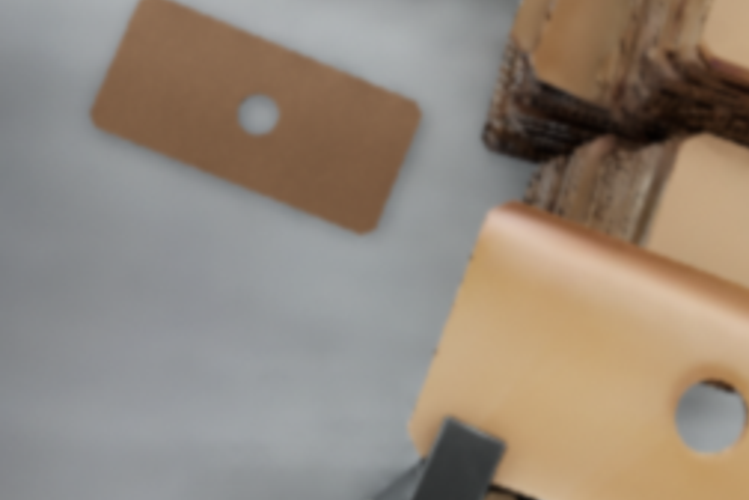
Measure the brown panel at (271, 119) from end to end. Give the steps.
Physical size ≈ 19.1 cm
Edge pixels: (116, 56), (398, 172)
Apparent size = √((398 − 116)² + (172 − 56)²) = 305 px
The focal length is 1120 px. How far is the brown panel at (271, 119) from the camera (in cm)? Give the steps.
Distance from the camera = focal length × physical size / apparent size = 1120 × 19.1 / 305 = 70.1 cm
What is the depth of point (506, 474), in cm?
37.9
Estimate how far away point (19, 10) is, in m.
0.71
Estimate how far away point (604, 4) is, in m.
0.54
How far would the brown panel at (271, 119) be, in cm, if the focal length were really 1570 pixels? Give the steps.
Distance from the camera = focal length × physical size / apparent size = 1570 × 19.1 / 305 = 98.3 cm
